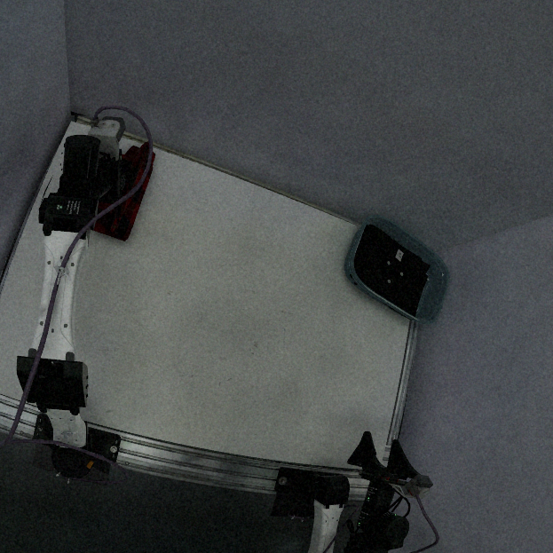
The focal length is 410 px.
Guess how far the blue plastic bin at 435,303 is from the lens. In cm, please.
119.0 cm.
Let me know the depth of the surface at 211,389. In cm, please.
95.5 cm.
How do the surface at 185,394 and the surface at 306,302 compare, which is closer to the camera?
The surface at 185,394.
How far off is the surface at 211,389 from the blue plastic bin at 435,303 (cm)?
70.8 cm.
What's nearer the camera in this picture, the surface at 77,237 or the surface at 287,217?
The surface at 77,237.
distance from the surface at 185,394 to the surface at 77,237 (cm)?
53.5 cm.
What's the difference between how far the surface at 210,396 is and how far the surface at 406,531 is from the camera (cm)?
28.3 cm.
